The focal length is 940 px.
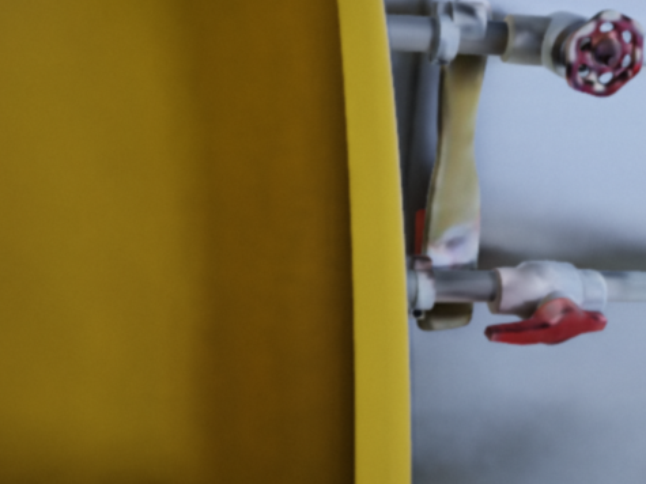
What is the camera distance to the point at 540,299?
0.574m

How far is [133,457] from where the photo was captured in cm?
12.4

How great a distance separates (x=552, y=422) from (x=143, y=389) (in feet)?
2.018

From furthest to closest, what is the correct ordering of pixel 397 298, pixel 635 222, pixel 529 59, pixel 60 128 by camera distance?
pixel 635 222 > pixel 529 59 > pixel 60 128 > pixel 397 298

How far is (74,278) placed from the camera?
0.422 feet

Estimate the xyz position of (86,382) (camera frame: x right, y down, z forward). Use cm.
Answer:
(-3.0, 1.8, 12.6)

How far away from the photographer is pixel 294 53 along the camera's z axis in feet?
0.468

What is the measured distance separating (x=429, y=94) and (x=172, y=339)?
49.1cm

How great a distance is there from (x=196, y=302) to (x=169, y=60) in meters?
0.038

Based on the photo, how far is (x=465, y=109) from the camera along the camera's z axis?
566 mm

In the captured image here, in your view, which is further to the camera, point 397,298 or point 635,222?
point 635,222

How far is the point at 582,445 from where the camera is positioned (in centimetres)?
70.9

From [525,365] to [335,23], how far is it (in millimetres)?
563

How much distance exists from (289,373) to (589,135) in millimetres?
539

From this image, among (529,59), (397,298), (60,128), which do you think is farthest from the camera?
(529,59)

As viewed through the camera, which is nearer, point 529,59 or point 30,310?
point 30,310

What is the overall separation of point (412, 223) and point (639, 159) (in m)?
0.167

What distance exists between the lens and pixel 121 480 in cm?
12.4

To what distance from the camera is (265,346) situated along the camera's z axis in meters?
0.127

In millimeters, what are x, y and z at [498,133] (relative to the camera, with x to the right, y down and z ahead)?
(116, -72, 614)

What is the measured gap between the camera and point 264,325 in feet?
0.417

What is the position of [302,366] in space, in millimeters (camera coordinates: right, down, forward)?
(-3, 16, 126)

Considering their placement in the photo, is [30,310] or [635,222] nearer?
[30,310]
